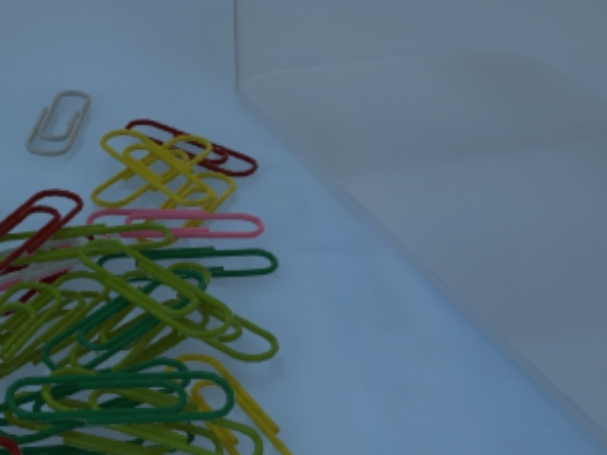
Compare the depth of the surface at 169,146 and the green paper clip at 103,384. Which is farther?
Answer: surface at 169,146
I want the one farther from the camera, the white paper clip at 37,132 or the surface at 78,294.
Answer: white paper clip at 37,132
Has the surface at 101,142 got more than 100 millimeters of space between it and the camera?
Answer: yep
